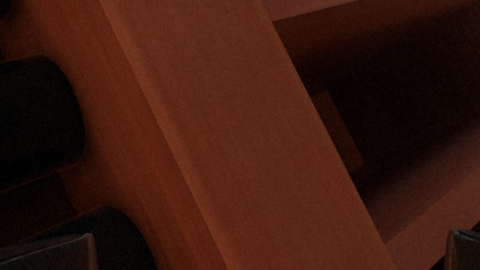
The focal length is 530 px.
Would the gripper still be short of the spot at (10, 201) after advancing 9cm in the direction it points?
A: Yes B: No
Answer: A
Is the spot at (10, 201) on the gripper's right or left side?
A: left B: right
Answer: A
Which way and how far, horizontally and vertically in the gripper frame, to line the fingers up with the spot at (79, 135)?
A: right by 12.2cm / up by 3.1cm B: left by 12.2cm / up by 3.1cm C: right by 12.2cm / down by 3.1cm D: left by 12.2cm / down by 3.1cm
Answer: D
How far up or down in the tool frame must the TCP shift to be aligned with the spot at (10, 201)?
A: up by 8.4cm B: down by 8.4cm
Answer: B
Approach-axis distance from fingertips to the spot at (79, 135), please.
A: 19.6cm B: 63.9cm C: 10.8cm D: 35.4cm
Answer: A
